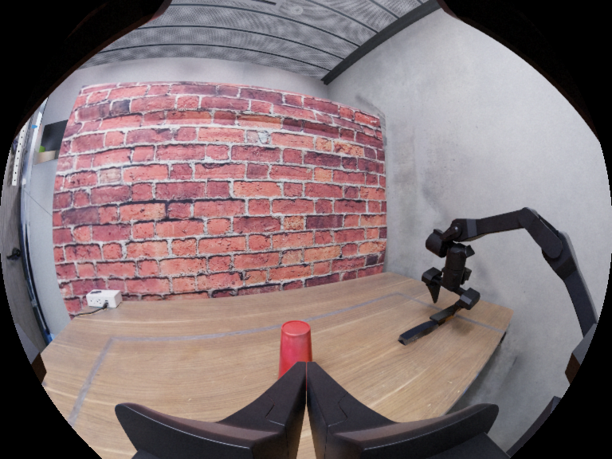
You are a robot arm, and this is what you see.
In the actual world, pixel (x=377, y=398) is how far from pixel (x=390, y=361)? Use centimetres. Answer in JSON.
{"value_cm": 12.4}
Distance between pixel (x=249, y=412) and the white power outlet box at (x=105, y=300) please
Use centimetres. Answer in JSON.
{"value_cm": 84.8}
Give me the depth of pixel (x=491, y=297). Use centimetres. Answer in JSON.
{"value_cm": 59.3}
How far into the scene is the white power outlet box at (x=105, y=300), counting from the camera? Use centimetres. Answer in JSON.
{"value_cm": 47.9}
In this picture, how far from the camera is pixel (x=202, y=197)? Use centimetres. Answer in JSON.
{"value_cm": 69.5}
